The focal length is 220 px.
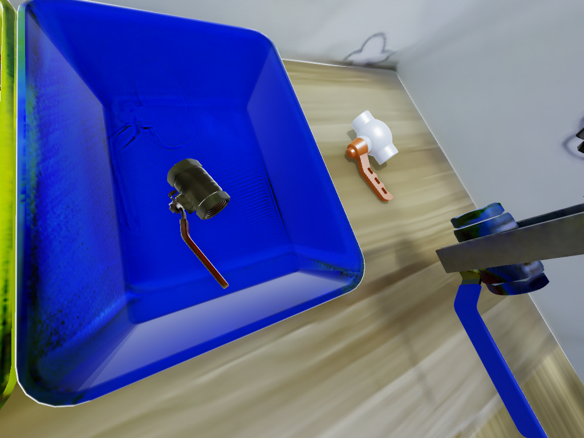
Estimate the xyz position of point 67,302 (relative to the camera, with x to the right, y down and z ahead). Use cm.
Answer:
(-11.6, 4.3, 11.4)

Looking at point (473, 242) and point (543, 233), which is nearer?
point (543, 233)

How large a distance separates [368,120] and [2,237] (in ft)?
1.110

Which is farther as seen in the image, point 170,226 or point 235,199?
point 235,199

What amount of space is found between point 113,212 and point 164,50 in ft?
0.499

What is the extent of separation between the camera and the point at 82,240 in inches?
5.42

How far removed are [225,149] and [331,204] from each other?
0.142m

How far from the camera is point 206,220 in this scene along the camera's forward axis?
211mm

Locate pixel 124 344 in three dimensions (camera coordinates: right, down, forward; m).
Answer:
(-0.099, 0.074, 0.131)

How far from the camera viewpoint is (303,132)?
7.65 inches

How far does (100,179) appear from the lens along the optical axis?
0.174m

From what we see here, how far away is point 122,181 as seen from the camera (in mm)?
199

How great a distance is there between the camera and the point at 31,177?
4.49 inches

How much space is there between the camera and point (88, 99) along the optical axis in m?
0.190

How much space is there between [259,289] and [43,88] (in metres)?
0.197

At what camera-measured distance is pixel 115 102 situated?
0.220 m

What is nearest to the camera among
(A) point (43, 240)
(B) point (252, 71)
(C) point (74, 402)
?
(C) point (74, 402)
